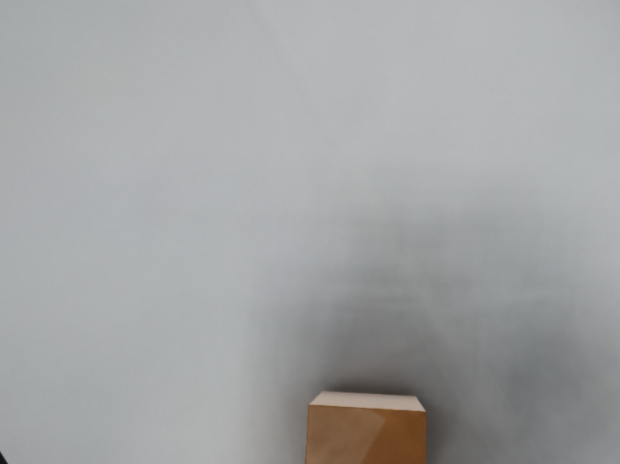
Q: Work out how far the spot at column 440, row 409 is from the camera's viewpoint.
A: Roughly 178 mm from the viewpoint.
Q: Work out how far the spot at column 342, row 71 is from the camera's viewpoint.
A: Roughly 222 mm from the viewpoint.
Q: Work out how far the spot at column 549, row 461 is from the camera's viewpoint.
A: Roughly 167 mm from the viewpoint.
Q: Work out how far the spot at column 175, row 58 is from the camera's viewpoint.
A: Roughly 237 mm from the viewpoint.
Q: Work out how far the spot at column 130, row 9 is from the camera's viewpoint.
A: Roughly 248 mm from the viewpoint.
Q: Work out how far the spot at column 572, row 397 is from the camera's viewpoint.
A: Roughly 171 mm from the viewpoint.
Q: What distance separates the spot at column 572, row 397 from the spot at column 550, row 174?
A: Roughly 97 mm.
